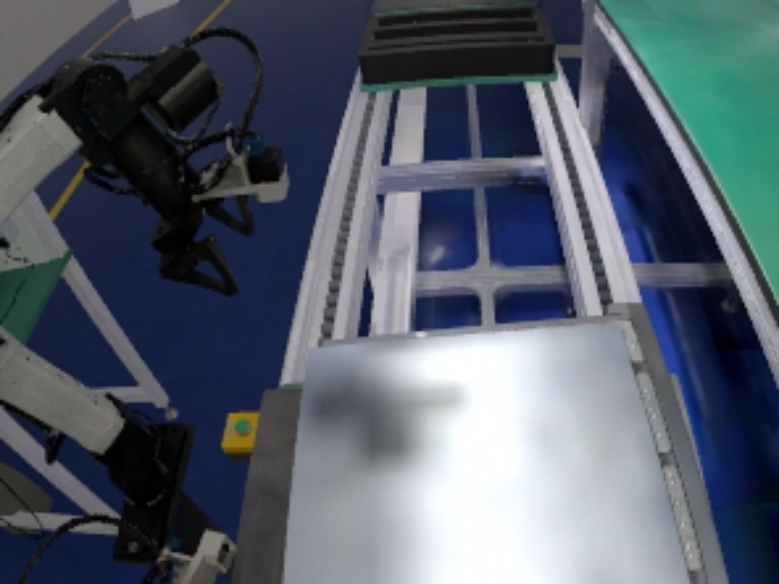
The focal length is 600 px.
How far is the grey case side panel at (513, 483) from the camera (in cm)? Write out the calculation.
Real size ≈ 35.4 cm
Edge pixels: (289, 500), (662, 472)
Size in pixels = √((662 - 289)² + (500 - 472)²) = 374 px
Depth = focal length × real size / size in pixels = 600 × 35.4 / 374 = 56.8 cm
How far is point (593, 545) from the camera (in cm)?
49.5
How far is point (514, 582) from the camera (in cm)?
48.0
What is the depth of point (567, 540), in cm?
50.1
